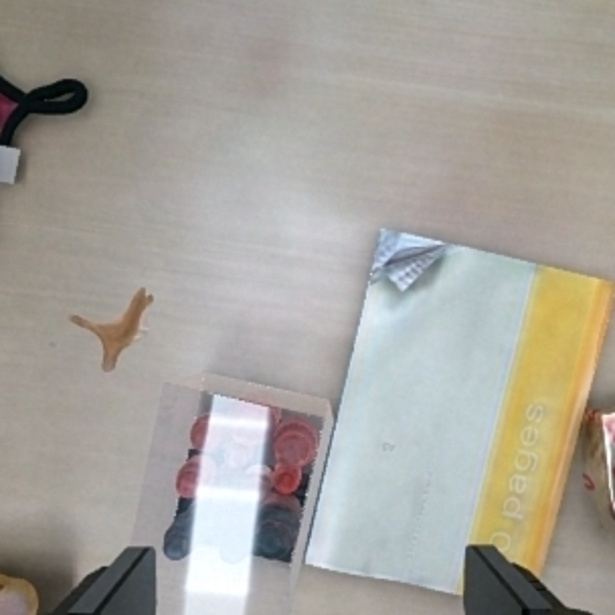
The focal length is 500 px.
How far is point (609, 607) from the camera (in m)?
0.326
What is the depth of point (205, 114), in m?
0.302
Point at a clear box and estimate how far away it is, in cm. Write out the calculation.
Position in the image: (221, 468)
Edge pixels: (142, 487), (309, 525)
Size in pixels = √((309 − 142)² + (525 − 487)²) = 171 px
Physical size ≈ 7.9 cm
Distance = focal length × physical size ÷ size in pixels = 500 × 7.9 ÷ 171 = 23.1 cm
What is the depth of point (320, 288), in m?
0.310
